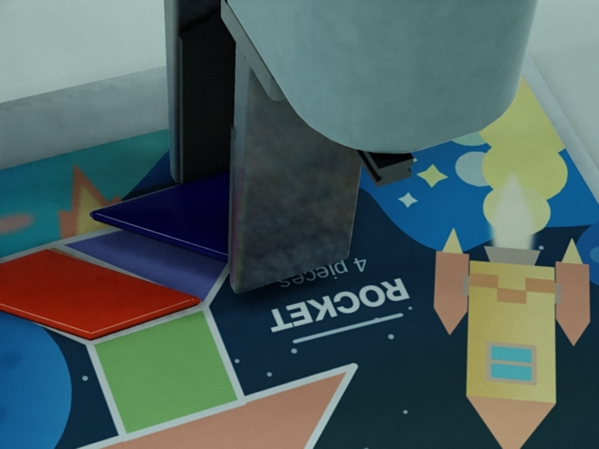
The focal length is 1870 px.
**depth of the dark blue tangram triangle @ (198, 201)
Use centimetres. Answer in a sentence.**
The camera sees the dark blue tangram triangle @ (198, 201) at a depth of 45.6 cm.

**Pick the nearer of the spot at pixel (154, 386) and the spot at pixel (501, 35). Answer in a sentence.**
Measured from the camera, the closer of the spot at pixel (154, 386) and the spot at pixel (501, 35) is the spot at pixel (501, 35).

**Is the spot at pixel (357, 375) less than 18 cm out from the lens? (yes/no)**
no

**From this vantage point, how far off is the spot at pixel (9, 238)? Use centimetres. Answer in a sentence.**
The estimated depth of the spot at pixel (9, 238) from the camera is 46.6 cm.

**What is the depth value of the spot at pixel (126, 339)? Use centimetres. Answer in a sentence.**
The distance from the camera to the spot at pixel (126, 339) comes out to 44.8 cm.

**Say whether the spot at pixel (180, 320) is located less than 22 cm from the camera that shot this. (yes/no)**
no

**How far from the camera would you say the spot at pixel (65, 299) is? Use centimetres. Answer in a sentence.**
The distance between the lens and the spot at pixel (65, 299) is 45.1 cm.

